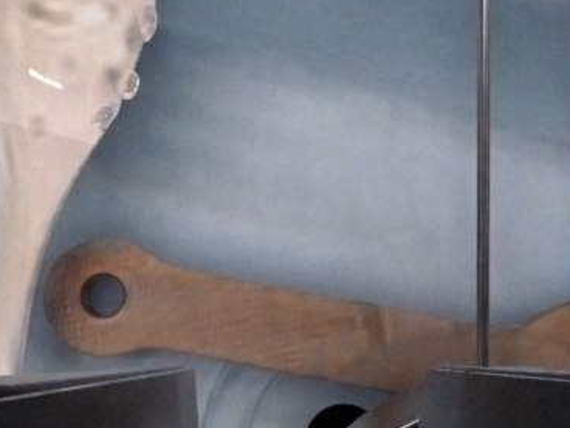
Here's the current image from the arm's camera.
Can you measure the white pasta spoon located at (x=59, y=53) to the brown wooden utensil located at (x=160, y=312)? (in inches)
Around 2.2 inches.
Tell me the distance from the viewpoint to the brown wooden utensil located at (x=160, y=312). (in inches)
It's about 6.0 inches away.
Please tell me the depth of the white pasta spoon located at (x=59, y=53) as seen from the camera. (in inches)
5.3 inches from the camera.
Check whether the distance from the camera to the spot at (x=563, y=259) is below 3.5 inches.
No
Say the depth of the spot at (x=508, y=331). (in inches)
I'd say 6.1 inches.
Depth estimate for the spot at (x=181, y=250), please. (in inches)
The depth is 6.4 inches.
